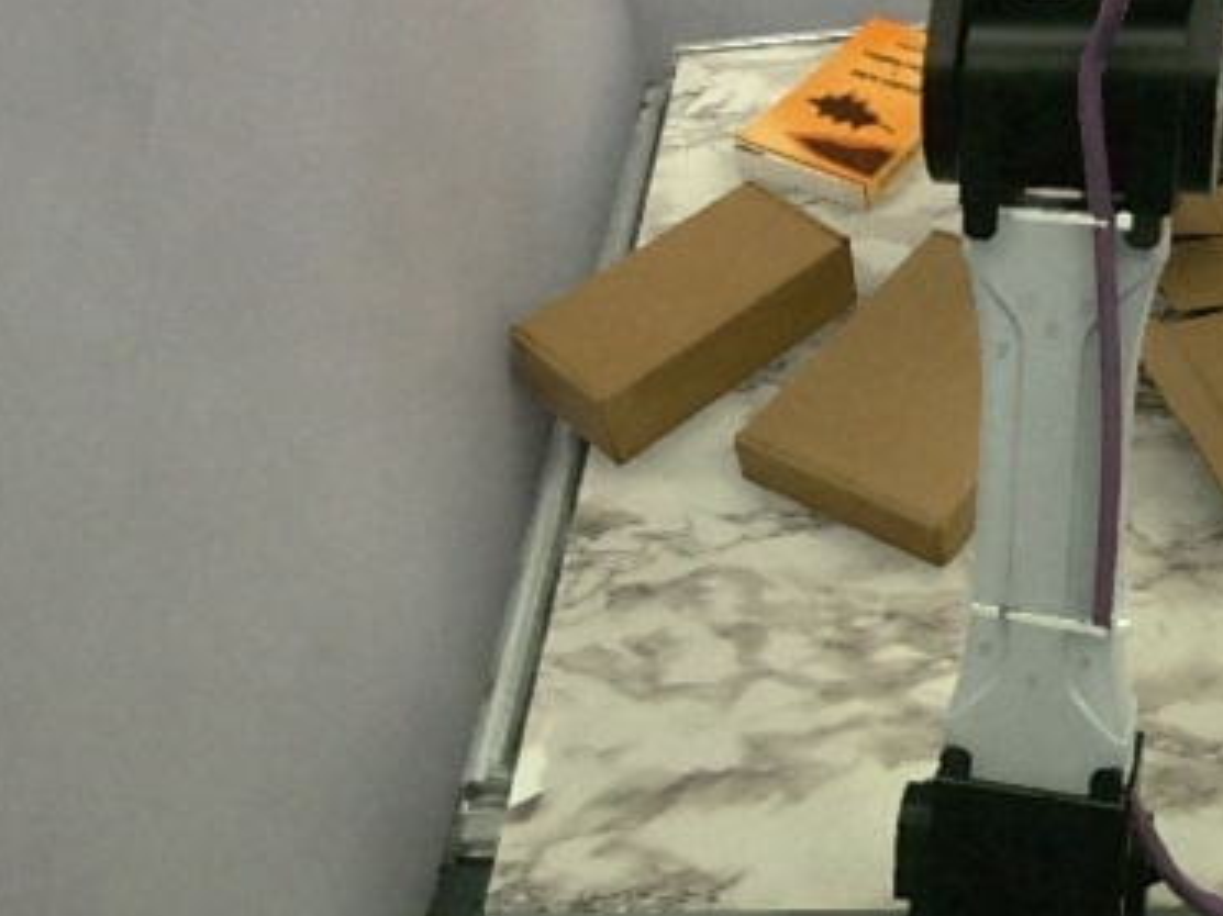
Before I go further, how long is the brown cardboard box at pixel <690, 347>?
19.7 centimetres.
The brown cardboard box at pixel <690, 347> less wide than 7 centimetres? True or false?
False.
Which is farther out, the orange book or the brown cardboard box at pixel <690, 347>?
The orange book.
